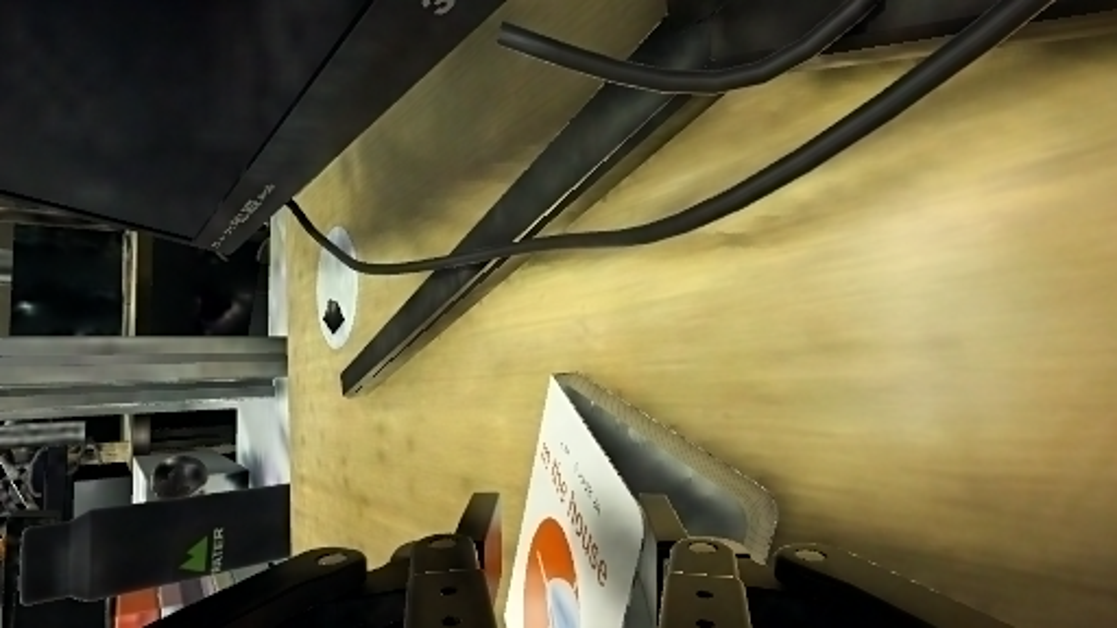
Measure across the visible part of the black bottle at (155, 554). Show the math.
Physical size ≈ 7.5 cm
Edge pixels: (149, 501), (160, 586)
Apparent size = √((160 − 149)² + (586 − 501)²) = 86 px
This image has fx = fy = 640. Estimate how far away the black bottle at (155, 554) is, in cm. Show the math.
Depth = focal length × physical size / apparent size = 640 × 7.5 / 86 = 55.8 cm
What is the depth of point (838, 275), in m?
0.15
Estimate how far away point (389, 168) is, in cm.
38.1
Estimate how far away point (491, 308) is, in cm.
28.5
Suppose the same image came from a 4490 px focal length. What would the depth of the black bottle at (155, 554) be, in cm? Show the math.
Depth = focal length × physical size / apparent size = 4490 × 7.5 / 86 = 391.6 cm
